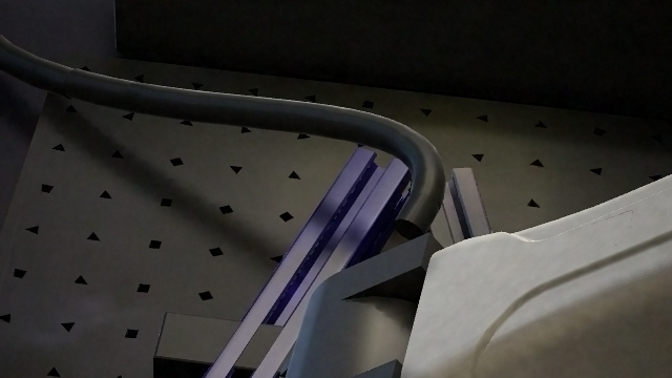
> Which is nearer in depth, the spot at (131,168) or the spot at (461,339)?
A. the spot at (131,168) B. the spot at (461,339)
B
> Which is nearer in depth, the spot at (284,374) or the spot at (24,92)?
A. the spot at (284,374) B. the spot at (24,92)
A
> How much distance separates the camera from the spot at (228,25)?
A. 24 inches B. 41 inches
B
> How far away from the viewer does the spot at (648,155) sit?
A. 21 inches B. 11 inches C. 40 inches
C
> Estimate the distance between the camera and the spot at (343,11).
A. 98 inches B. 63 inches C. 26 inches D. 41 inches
D
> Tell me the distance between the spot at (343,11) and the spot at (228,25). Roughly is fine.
2 inches
